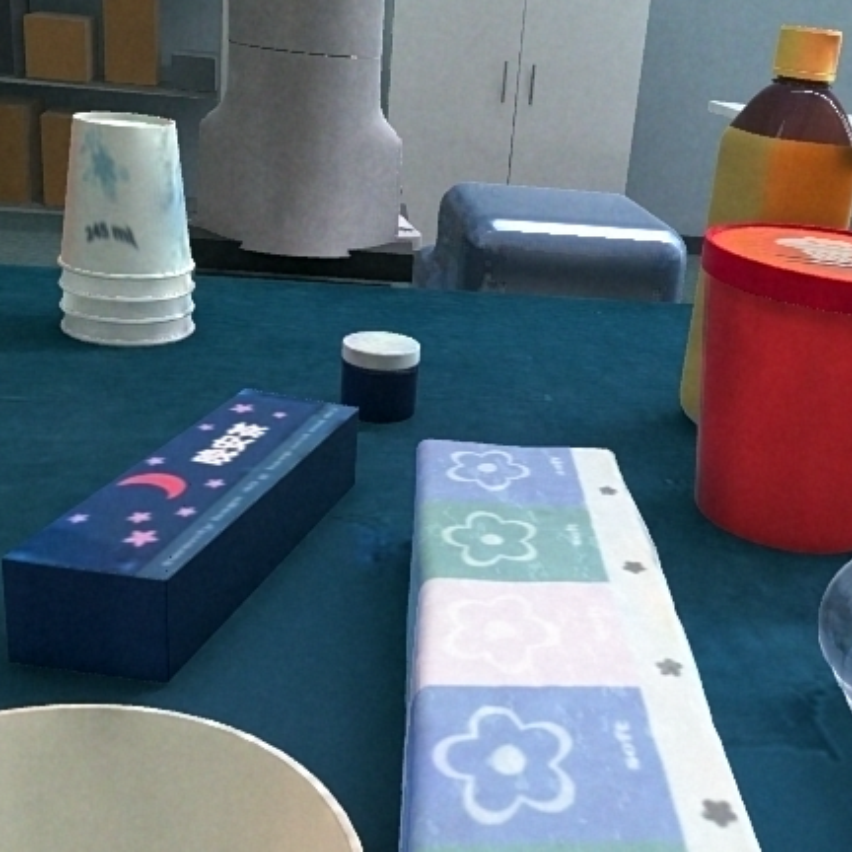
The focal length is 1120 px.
Set the gripper width for the dark blue box near x=164, y=535: how wide is it?
Around 6.5 centimeters
What is the distance between the camera and the red bucket near x=829, y=417?
Around 45.1 centimeters
Compute the norm of the vector from the dark blue box near x=164, y=535 to the red bucket near x=829, y=417.
Around 25.5 centimeters
